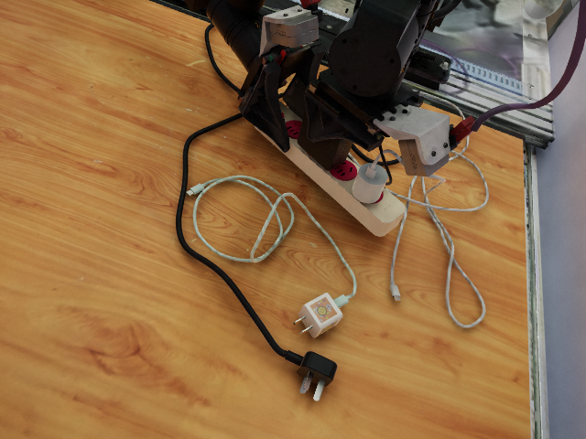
In this image, the depth of the white round plug at (370, 187) is roughly 51cm.
The segment joining the thick black cable at (179, 230) and the white round plug at (370, 187) has a length of 23cm.
The distance between the lens and the thick black cable at (179, 230) is 52cm.
For the spot at pixel (123, 102) versus the spot at pixel (152, 309), the deeper object is the spot at pixel (123, 102).
From the lens, the white square plug at (320, 309) is about 47cm away.
The camera depth at the black plug at (313, 364) is 44cm.
